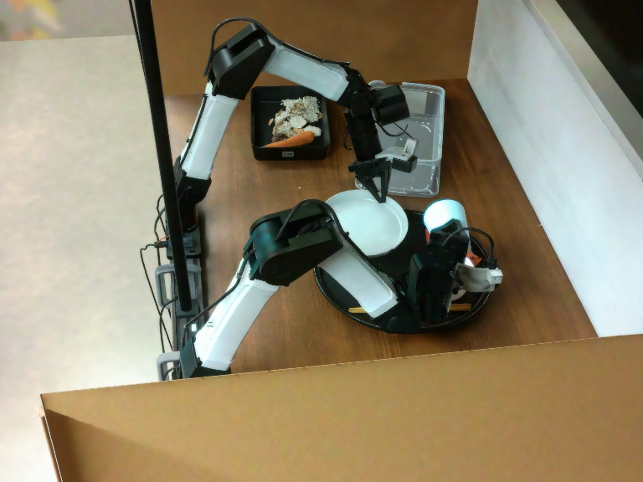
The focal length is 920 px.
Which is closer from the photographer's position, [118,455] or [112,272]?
[118,455]

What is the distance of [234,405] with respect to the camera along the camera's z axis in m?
0.709

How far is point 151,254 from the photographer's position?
3.000 m

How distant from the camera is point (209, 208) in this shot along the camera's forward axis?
2.019 m

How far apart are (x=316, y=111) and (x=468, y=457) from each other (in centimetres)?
158.2

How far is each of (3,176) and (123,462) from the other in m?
2.770

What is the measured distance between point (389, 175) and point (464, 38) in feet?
2.136

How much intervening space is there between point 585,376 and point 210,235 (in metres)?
1.286

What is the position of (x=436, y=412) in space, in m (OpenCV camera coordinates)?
(0.094, 0.139, 0.753)

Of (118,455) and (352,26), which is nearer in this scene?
(118,455)

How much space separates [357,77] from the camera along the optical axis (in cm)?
181.0

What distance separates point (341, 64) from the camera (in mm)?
1793

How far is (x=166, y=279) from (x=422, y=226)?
1179 millimetres

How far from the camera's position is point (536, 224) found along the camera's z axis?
2007 millimetres

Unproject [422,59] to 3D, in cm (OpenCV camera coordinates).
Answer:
(26.2, -47.1, 240.4)

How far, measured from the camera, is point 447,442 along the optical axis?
782 mm

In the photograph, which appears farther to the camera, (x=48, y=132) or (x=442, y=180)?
(x=48, y=132)

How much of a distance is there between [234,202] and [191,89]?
463 mm

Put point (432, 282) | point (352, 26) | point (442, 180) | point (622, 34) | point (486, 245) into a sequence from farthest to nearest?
point (352, 26), point (442, 180), point (486, 245), point (622, 34), point (432, 282)

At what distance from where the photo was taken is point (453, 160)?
2.179 m

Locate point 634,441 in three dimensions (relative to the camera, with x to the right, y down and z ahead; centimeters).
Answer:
(27.8, 17.8, 82.2)

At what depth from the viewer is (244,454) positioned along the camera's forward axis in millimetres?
751

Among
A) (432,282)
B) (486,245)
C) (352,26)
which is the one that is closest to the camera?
(432,282)
